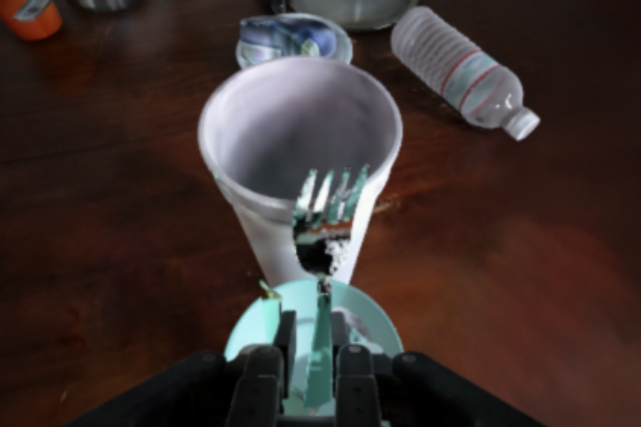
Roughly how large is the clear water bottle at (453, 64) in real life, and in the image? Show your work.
Actual size ≈ 17.2 cm
Endpoints: (402, 18), (513, 118)
Size in the image = √((513 − 402)² + (118 − 18)²) = 149 px
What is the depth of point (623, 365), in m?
0.316
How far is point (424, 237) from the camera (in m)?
0.372
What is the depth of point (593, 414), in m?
0.298
